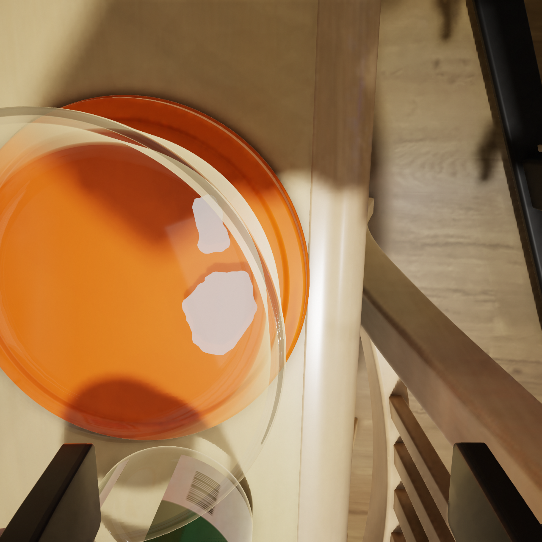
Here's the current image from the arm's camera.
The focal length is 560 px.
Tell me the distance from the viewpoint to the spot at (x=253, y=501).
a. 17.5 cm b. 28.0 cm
b. 28.0 cm
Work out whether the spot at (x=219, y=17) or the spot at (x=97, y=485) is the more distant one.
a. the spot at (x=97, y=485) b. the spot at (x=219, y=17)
b. the spot at (x=219, y=17)
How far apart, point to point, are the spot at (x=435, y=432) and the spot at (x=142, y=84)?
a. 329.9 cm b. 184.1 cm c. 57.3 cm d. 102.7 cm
d. 102.7 cm
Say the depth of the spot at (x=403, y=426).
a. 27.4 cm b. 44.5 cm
b. 44.5 cm
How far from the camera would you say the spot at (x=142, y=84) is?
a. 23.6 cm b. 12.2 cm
a. 23.6 cm
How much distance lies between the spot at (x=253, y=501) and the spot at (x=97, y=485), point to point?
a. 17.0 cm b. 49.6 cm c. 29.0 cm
a. 17.0 cm
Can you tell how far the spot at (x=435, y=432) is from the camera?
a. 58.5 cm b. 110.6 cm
b. 110.6 cm
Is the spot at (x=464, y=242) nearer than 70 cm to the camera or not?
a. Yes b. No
b. No
